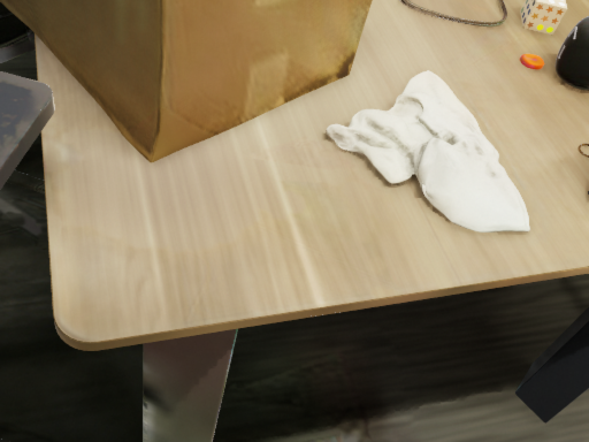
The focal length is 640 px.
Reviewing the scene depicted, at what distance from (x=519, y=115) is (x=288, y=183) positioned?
1.389 ft

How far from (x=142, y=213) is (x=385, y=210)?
1.008ft

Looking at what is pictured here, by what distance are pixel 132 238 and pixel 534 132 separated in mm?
632

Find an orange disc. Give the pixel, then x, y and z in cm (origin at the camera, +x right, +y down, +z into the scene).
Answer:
(536, 60), at (41.8, -27.7, 111.2)

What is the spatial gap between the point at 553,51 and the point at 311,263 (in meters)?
0.70

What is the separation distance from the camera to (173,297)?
69.5 cm

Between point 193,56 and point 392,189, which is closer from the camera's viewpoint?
point 193,56

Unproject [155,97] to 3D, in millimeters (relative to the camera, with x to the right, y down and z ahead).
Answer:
(-159, -142, 741)

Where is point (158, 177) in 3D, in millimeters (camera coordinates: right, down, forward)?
(-169, -53, 798)

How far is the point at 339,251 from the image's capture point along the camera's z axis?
0.78 m

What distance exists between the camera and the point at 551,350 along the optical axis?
57.34 inches

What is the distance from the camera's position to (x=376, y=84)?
3.280ft

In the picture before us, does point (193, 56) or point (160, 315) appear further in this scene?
point (193, 56)

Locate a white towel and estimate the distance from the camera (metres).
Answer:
[425, 116], 0.913 metres

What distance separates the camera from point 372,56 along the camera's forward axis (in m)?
1.04

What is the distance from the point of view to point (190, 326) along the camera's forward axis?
67.7 centimetres

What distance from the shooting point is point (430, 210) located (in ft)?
2.79

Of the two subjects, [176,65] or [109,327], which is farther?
[176,65]

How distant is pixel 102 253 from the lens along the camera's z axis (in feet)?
2.34
